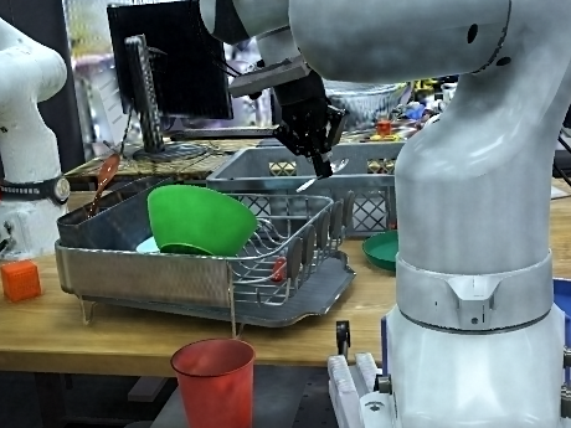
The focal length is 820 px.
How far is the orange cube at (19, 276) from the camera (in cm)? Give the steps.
Real span ≈ 6.6 cm
Edge pixels: (16, 261), (24, 298)
Span in pixels = √((24 − 16)² + (298 − 261)²) = 38 px
Depth = focal length × real span ÷ span in pixels = 820 × 6.6 ÷ 38 = 142.4 cm
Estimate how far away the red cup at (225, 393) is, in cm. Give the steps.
Real span ≈ 6.5 cm
Edge pixels: (181, 393), (251, 393)
Span in pixels = 251 − 181 = 70 px
Depth = focal length × real span ÷ span in pixels = 820 × 6.5 ÷ 70 = 76.1 cm
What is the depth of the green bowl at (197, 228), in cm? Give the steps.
Real span ≈ 14.9 cm
Edge pixels: (148, 217), (258, 223)
Span in pixels = √((258 − 148)² + (223 − 217)²) = 110 px
Depth = focal length × real span ÷ span in pixels = 820 × 14.9 ÷ 110 = 111.1 cm
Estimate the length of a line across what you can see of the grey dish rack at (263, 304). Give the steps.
Real span ≈ 45.5 cm
Edge pixels: (58, 272), (348, 263)
Span in pixels = √((348 − 58)² + (272 − 263)²) = 290 px
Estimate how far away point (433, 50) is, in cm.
54.0
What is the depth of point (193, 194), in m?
1.070
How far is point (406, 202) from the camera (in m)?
0.606
